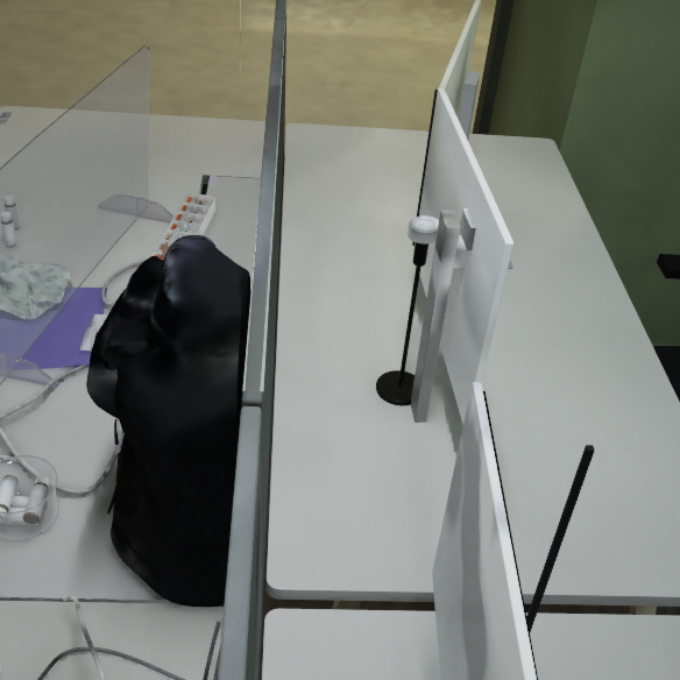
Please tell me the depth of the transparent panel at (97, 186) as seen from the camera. Depth: 1.83 meters.
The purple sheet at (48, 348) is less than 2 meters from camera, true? yes
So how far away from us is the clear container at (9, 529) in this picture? It's about 1.34 meters away.
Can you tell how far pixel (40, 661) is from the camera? Pixel (40, 661) sits about 1.21 meters away.
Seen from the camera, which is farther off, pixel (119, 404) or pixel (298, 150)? Pixel (298, 150) is deeper.
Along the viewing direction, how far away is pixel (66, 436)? Somewhere near 1.53 meters.
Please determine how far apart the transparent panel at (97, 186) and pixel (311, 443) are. Approximately 0.71 meters.
